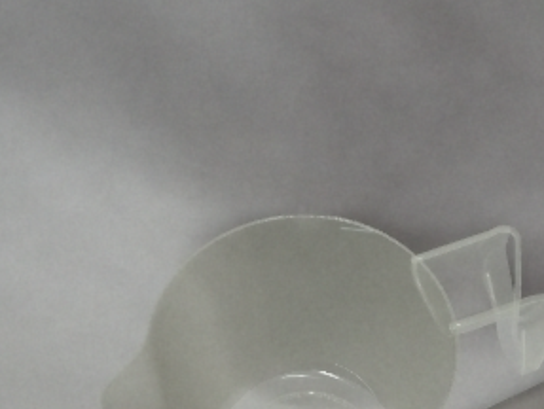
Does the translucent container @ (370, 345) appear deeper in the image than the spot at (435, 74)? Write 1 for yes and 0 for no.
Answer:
1
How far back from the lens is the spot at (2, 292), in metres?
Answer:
0.268 metres
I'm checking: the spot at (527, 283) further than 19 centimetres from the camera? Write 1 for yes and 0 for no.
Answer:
1
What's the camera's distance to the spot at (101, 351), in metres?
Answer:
0.291 metres
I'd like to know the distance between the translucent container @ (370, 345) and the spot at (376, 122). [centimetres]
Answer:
9.3 centimetres
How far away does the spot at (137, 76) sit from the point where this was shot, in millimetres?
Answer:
200 millimetres
